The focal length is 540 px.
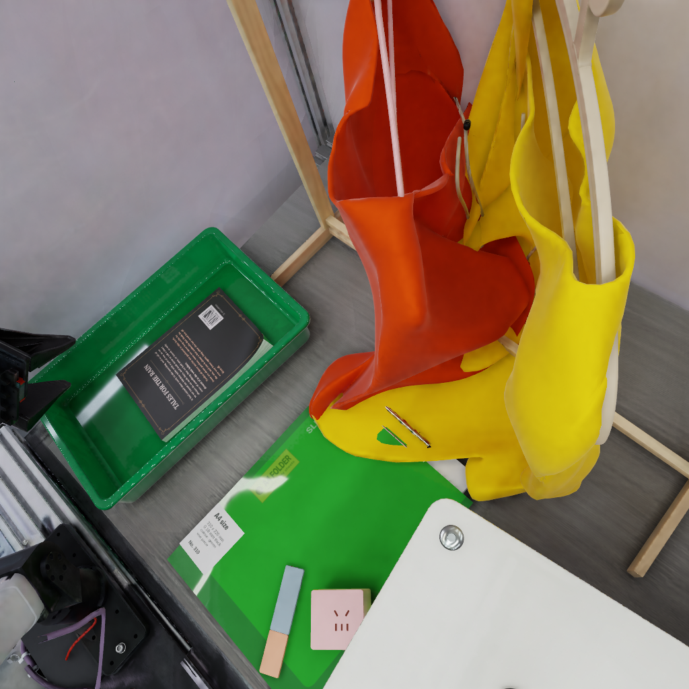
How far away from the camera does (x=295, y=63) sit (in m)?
0.862

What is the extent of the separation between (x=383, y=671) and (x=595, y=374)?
203 mm

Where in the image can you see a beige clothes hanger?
(581, 56)

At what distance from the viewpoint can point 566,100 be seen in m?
0.569

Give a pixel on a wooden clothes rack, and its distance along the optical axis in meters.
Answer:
(278, 90), 0.608 meters

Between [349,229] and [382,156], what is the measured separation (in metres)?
0.280

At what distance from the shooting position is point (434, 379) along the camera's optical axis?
70.3 centimetres

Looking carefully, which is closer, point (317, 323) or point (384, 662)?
point (384, 662)

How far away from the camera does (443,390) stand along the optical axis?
715mm

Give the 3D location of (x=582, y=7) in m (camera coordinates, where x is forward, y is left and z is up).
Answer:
(0.290, -0.128, 0.182)

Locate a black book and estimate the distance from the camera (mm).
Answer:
(171, 395), 800 mm

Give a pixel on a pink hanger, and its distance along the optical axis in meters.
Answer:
(389, 90), 0.369 meters

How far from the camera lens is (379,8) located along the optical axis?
0.362 meters

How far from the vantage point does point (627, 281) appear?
10.43 inches

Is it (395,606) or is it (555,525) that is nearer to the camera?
(395,606)

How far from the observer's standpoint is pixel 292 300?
75.7 cm

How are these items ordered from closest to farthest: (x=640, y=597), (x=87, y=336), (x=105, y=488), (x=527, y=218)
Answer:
(x=527, y=218) < (x=640, y=597) < (x=105, y=488) < (x=87, y=336)

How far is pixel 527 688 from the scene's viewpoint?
29.0 cm

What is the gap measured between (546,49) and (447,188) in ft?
0.474

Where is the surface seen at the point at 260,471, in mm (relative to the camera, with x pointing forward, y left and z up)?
(724, 113, -171)

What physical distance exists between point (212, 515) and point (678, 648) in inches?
21.94
